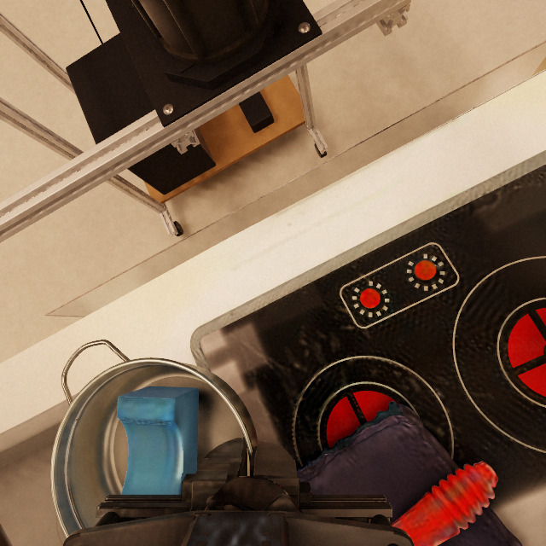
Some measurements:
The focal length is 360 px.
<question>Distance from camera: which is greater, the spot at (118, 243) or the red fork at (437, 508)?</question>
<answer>The spot at (118, 243) sits farther back.</answer>
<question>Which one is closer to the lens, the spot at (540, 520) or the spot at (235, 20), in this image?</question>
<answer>The spot at (540, 520) is nearer the lens.</answer>
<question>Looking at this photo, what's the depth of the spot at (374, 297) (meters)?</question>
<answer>Looks like 0.221 meters.</answer>
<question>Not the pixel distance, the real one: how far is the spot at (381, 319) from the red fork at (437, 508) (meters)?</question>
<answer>Somewhere around 0.098 meters.</answer>
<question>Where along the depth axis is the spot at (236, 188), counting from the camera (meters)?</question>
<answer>I'd estimate 1.000 meters.</answer>
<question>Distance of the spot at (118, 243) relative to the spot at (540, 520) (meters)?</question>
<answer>I'd say 1.064 meters.</answer>
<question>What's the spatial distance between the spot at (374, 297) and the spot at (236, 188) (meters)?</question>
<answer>The distance is about 0.834 meters.</answer>
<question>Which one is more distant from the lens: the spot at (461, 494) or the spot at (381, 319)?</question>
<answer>The spot at (381, 319) sits farther back.</answer>
